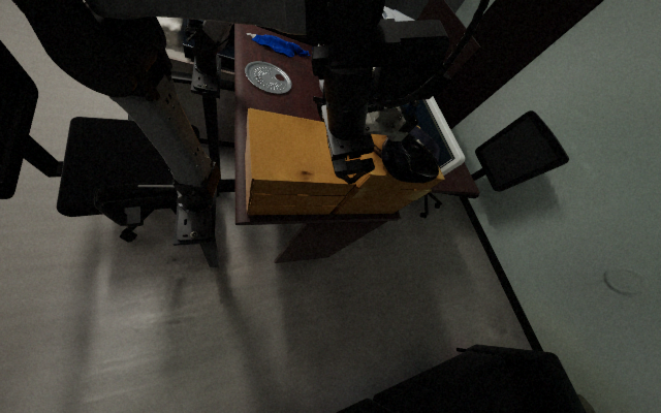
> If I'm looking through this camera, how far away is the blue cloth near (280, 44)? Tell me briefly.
99.4 cm, roughly.
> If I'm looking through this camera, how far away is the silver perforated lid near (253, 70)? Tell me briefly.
86.3 cm, roughly.
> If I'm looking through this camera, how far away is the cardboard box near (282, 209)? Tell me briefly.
59.8 cm, roughly.
